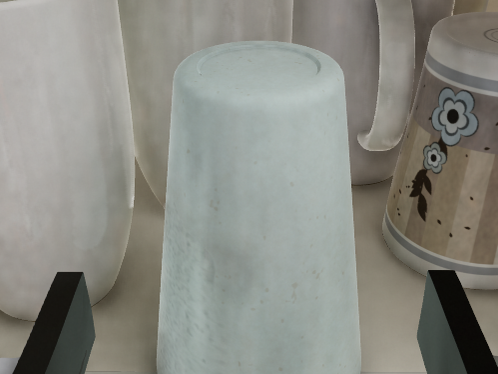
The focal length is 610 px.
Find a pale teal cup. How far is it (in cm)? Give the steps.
Pixel: (264, 304)
Edges: (163, 240), (354, 240)
Size in the image = 354 - 163 = 191 px
True size ≈ 6.6 cm
Depth = focal length · true size / size in the image = 610 · 6.6 / 191 = 21.1 cm
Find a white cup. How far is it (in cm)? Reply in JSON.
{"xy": [31, 154], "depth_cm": 21.7}
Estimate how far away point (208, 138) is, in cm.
17.9
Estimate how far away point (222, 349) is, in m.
0.212
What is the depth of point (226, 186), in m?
0.183
